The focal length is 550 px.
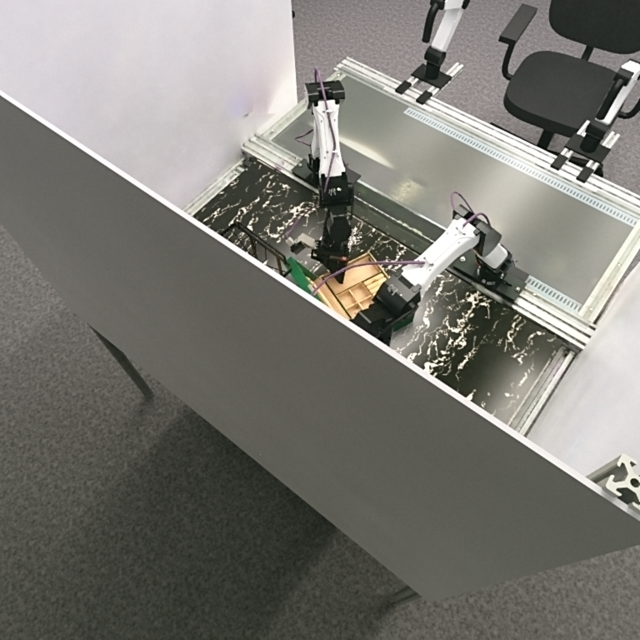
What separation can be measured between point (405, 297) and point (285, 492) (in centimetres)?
118.2

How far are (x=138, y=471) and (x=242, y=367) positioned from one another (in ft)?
4.955

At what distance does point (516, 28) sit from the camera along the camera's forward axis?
225.6 centimetres

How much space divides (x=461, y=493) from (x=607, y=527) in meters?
0.172

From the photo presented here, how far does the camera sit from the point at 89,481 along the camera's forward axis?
2057mm

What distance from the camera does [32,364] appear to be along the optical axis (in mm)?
2302

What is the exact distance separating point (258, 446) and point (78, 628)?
1.188 meters

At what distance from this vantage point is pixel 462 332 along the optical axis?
1.485 meters

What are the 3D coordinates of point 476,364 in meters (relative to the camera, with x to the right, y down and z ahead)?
(0.412, 0.118, 1.438)

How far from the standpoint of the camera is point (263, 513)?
198.9 centimetres

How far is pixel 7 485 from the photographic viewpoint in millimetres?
2054

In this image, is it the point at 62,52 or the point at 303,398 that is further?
the point at 62,52

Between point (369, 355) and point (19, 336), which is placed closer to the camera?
point (369, 355)

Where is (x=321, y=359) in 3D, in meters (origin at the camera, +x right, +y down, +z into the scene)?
(0.001, 0.039, 0.542)

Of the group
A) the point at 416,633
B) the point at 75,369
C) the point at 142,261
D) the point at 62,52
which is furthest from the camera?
the point at 75,369

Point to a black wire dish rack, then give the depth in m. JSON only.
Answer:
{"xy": [238, 226], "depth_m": 1.354}

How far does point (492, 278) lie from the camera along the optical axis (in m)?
1.524

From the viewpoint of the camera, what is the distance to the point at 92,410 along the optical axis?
2196 millimetres
